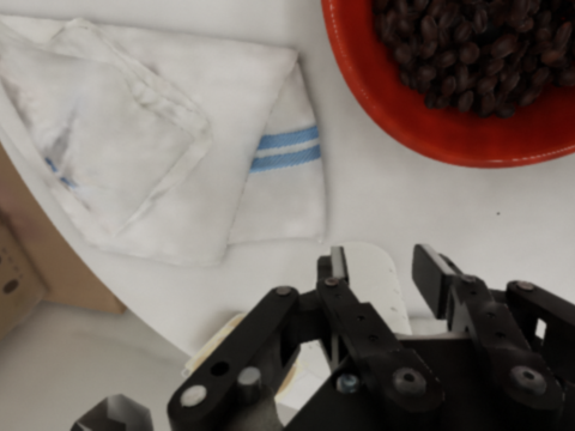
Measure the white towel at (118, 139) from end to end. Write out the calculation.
Real size ≈ 22.7 cm
Opposite edges: (0, 123), (322, 169)
Size in pixels = √((322 − 0)² + (169 − 123)²) = 325 px
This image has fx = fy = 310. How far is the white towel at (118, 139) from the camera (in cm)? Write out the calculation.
Depth = focal length × real size / size in pixels = 310 × 22.7 / 325 = 21.7 cm
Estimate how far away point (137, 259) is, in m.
0.300
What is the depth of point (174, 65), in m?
0.187
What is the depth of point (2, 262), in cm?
57.1
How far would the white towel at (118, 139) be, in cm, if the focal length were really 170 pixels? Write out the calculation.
Depth = focal length × real size / size in pixels = 170 × 22.7 / 325 = 11.9 cm
